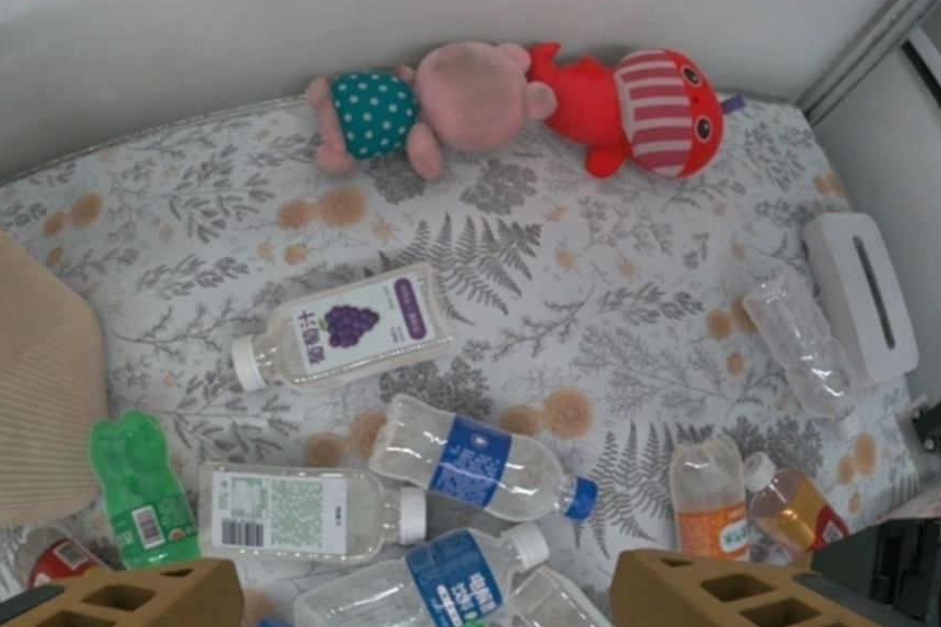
For the clear plastic bottle located at column 720, row 487 versus the pink pig plush located at column 486, row 83, the item nearer the tool tip is the clear plastic bottle.
The green plastic bottle located at column 131, row 458 lies roughly 28.4 cm from the fingertips.
The gap from the gripper tips to the surface at column 378, row 373 is around 28.9 cm.
Projected onto the approach axis, the distance from the fingertips to the surface at column 503, row 327 comes to 30.6 cm.
The distance between the lens and the surface at column 179, row 370 is 36.9 cm.
Laterally, the surface at column 179, row 370 lies away from the gripper tips by 19.5 cm left.
The surface at column 503, row 327 is positioned to the gripper's right.
